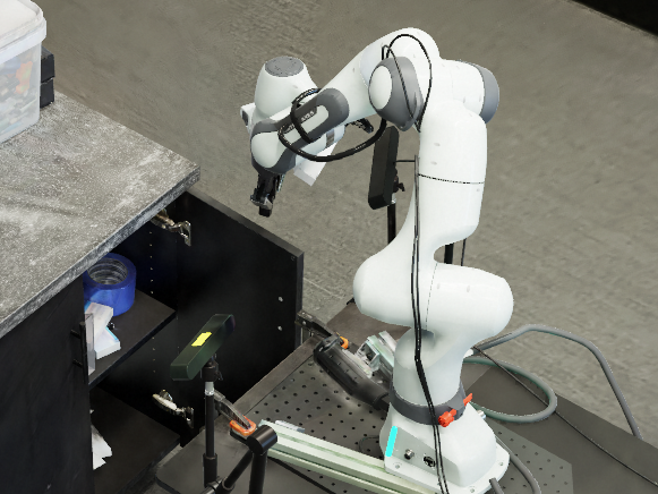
* **depth reading for the point at (616, 240) (m):** 5.47
* **closer one (the point at (561, 130), the translucent plastic tub at (3, 94)):** translucent plastic tub at (3, 94)
* **depth of the point at (413, 365) (m):** 3.65
* **the point at (589, 156) distance to camera (m):** 5.70
* **farther item, the point at (194, 435) vs the point at (34, 313):** point at (194, 435)
* **est. distance the point at (561, 130) to the translucent plastic tub at (3, 94) (m):** 1.95
* **the point at (432, 393) distance to camera (m):** 3.68
